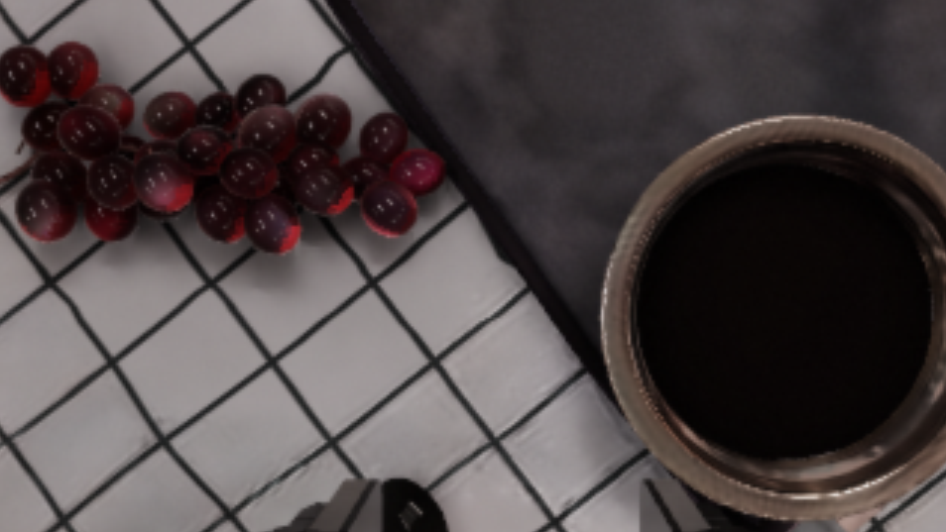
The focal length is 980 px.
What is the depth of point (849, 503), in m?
0.322
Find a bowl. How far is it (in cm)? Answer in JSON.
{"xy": [807, 349], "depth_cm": 34.7}
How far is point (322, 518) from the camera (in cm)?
16.5
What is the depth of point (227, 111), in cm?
35.3
